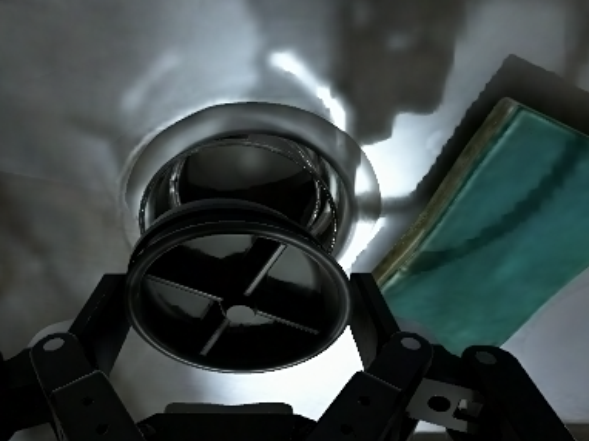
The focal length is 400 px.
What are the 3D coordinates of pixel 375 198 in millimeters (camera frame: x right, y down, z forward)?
(35, -10, 181)

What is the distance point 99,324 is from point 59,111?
85mm

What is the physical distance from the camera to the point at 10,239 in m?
0.181

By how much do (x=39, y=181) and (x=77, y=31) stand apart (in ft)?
0.228

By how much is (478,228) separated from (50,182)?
0.179 metres

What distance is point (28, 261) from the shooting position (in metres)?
0.189

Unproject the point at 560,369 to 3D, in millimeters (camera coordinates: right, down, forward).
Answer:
(154, 87, 248)

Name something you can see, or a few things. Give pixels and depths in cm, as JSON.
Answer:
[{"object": "black sink stopper", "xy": [205, 292], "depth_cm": 14.1}]

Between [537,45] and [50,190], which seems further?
[50,190]

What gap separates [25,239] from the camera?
18.2cm

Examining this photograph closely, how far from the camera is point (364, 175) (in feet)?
0.571

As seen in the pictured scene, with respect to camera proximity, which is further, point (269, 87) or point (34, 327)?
point (34, 327)

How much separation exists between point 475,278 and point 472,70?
0.085 metres

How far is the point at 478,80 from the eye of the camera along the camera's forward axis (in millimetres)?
153

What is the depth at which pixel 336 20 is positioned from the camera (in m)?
0.137

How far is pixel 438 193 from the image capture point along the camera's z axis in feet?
0.553

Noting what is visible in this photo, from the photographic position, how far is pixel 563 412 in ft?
0.898
